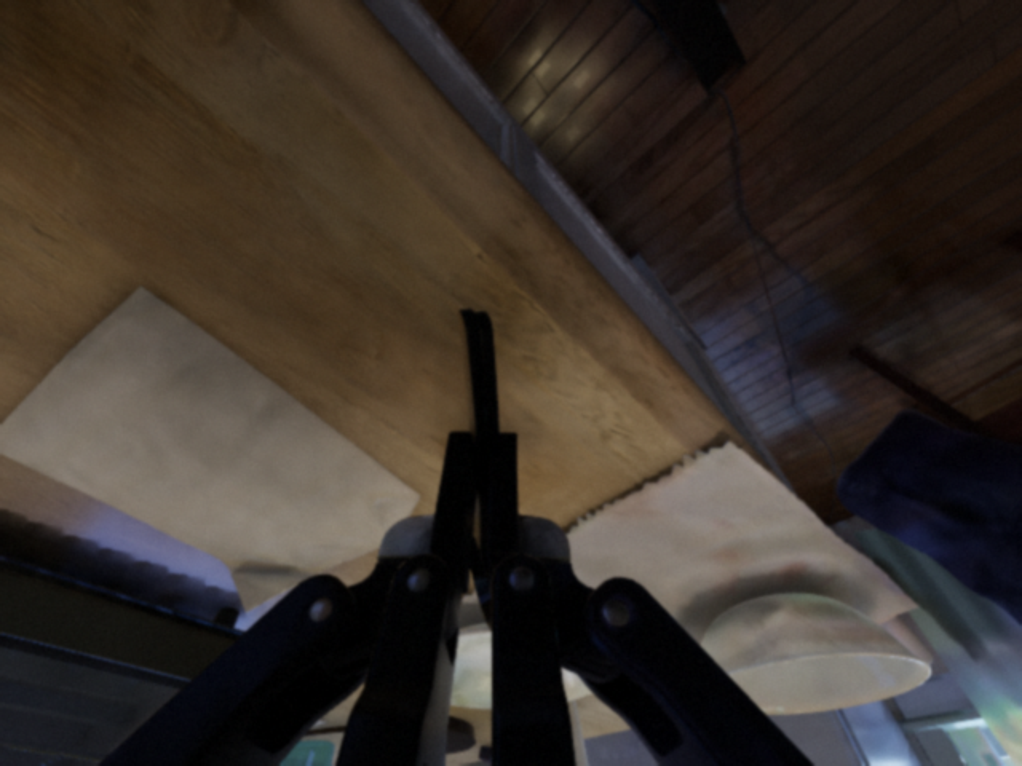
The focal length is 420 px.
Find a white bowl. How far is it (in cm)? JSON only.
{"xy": [775, 650], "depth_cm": 24.2}
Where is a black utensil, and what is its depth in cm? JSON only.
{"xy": [484, 321], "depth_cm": 9.8}
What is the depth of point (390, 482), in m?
0.21
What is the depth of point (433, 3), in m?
0.78
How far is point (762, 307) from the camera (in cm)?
116.9
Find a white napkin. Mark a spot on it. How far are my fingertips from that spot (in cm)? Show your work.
Where the fingertips would meet: at (483, 455), depth ~ 12.7 cm
White napkin: at (109, 415), depth ~ 18.4 cm
Forward = object depth - fingertip depth = 18.4 - 12.7 = 5.7 cm
Right of the fingertips ~ -16.7 cm
Down from the fingertips ~ -0.7 cm
Straight-line distance = sqrt(forward**2 + right**2 + down**2) = sqrt(5.7**2 + (-16.7)**2 + (-0.7)**2) = 17.7 cm
